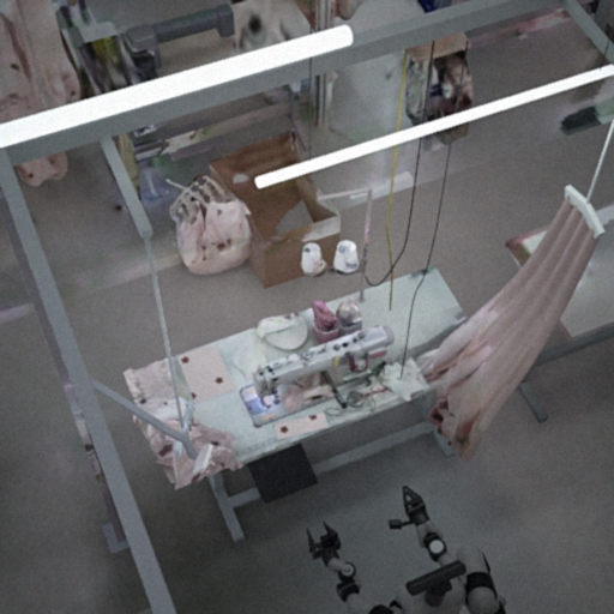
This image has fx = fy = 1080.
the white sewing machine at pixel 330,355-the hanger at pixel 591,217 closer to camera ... The hanger.
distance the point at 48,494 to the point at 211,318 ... 1.16 metres.
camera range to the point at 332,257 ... 5.42 metres.
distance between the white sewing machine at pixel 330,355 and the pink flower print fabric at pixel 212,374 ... 0.50 metres.
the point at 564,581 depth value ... 4.55 metres.
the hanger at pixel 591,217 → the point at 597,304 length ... 1.03 metres.
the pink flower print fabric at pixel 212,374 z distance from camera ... 4.20 metres.
